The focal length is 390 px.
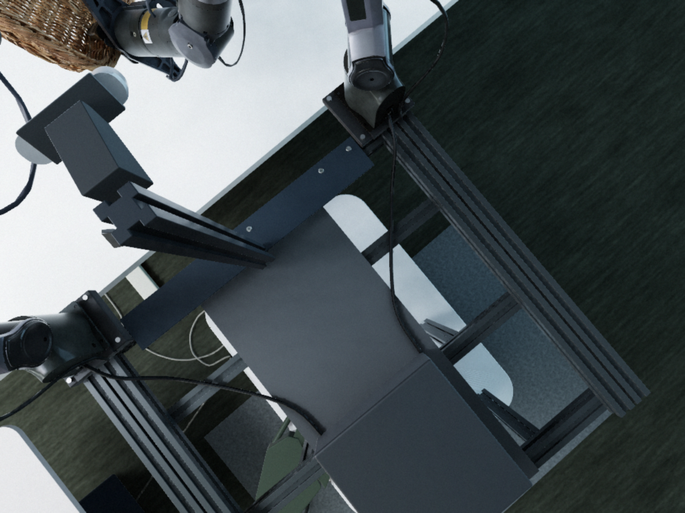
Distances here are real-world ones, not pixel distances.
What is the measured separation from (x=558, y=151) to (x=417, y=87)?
1.942ft

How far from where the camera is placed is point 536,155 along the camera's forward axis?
1.480 m

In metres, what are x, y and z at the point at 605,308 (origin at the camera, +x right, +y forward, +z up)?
(0.975, 1.439, -0.195)

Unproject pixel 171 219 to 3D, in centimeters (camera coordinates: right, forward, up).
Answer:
(-11.9, 27.0, 2.6)

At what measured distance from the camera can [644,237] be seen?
1457 millimetres

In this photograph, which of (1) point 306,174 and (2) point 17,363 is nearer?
(2) point 17,363

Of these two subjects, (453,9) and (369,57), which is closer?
(369,57)

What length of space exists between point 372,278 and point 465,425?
0.267m

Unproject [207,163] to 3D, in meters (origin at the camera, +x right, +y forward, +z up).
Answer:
(-0.250, 0.715, 0.172)

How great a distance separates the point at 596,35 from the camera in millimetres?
1513

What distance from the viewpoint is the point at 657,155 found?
4.854 feet

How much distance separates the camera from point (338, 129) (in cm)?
148.9

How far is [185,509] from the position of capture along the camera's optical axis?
2.035 ft

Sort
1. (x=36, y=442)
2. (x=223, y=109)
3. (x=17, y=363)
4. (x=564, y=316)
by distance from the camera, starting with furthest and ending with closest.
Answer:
1. (x=36, y=442)
2. (x=223, y=109)
3. (x=564, y=316)
4. (x=17, y=363)

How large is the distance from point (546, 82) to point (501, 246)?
1.191m

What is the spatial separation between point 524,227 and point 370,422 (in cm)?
114.6

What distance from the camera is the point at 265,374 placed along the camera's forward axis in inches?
25.90

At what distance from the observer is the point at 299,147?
1.484 meters

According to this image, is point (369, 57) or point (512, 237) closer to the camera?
point (369, 57)

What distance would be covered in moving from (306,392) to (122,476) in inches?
46.79

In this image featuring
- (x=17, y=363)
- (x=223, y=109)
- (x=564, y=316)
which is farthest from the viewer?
(x=223, y=109)

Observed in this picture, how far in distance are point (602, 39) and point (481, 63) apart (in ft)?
1.583

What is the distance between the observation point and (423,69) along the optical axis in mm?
1505
